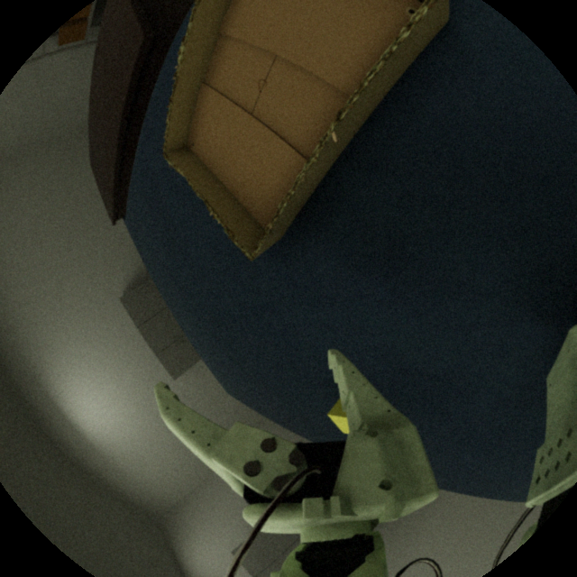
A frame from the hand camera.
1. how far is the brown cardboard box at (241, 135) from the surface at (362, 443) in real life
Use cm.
21.6 centimeters.
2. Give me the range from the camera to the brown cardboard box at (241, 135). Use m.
0.169 meters.
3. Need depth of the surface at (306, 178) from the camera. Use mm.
131 millimeters.
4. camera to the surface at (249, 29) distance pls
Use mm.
101 millimeters.
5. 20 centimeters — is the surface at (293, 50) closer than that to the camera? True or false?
True.
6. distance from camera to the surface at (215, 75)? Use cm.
14.8 centimeters.
